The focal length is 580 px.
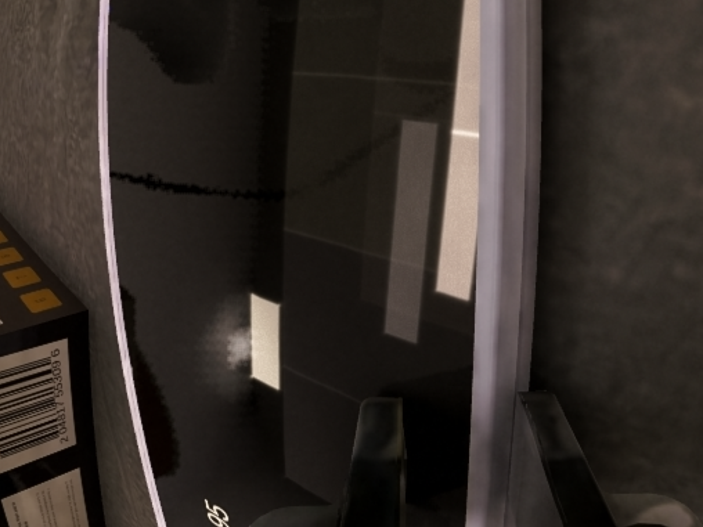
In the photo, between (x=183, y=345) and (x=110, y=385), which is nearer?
(x=183, y=345)

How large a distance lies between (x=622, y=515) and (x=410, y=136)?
0.195ft

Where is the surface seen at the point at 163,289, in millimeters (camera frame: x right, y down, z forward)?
(-44, 6, 129)

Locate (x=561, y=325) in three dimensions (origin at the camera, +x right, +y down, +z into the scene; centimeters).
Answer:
(3.5, 1.1, 9.2)

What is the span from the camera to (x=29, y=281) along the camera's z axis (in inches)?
8.00

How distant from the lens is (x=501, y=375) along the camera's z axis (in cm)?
8.4

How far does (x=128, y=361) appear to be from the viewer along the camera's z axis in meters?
0.150

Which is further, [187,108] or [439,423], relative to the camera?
[187,108]

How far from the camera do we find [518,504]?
0.280 feet

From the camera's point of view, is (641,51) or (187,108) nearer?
(641,51)

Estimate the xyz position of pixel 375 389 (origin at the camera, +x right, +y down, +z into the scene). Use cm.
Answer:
(0.4, 2.1, 9.6)

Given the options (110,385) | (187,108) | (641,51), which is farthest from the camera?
(110,385)

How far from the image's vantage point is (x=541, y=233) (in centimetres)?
9.0

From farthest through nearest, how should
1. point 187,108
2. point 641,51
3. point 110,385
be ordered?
point 110,385
point 187,108
point 641,51

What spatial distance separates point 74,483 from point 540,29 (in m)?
0.246

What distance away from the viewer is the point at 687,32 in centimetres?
6.9

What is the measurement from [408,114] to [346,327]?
0.037 metres

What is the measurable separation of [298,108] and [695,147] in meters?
0.064

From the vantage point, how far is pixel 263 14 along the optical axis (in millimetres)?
94

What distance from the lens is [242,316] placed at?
0.113m

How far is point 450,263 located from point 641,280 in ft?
0.101

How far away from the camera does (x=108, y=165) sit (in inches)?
5.38
